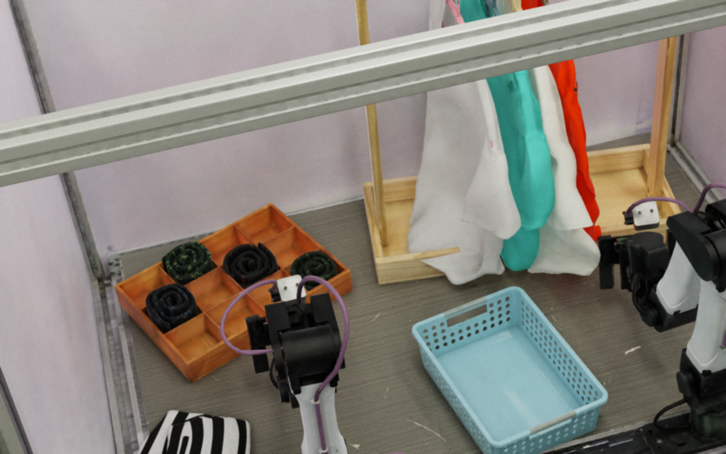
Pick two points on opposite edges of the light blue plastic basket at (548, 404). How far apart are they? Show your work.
Actual size ≈ 21.5 cm
Edge pixels: (454, 411), (562, 337)
Size in the image = sqrt((562 - 454)^2 + (411 - 337)^2) = 131 px
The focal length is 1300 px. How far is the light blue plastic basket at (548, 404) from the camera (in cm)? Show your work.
Distance from the camera = focal length * actual size / size in the image = 1300 * 21.5 / 131 = 213.4 cm
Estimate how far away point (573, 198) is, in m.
2.07
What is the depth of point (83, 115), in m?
1.13
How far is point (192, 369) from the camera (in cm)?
222.1
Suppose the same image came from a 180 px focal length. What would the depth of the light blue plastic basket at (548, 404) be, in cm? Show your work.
Distance from the camera = focal length * actual size / size in the image = 180 * 21.5 / 131 = 29.5 cm
